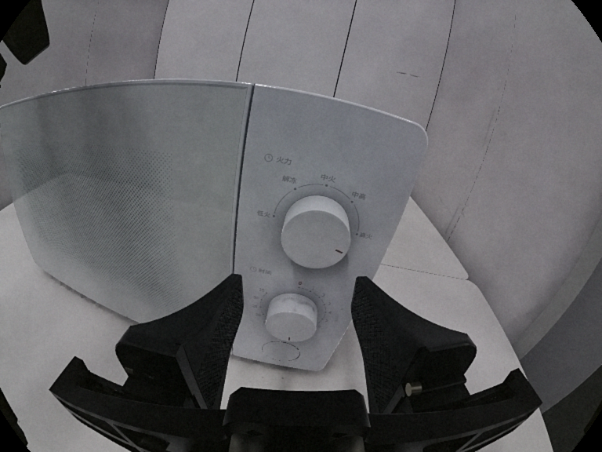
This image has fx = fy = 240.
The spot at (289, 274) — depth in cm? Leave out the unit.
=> 16.0
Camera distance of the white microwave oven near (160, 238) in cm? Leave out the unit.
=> 15.6
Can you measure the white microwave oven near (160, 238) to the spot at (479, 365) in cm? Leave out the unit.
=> 43.9
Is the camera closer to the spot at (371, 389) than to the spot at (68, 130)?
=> Yes
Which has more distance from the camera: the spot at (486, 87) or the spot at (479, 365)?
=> spot at (486, 87)
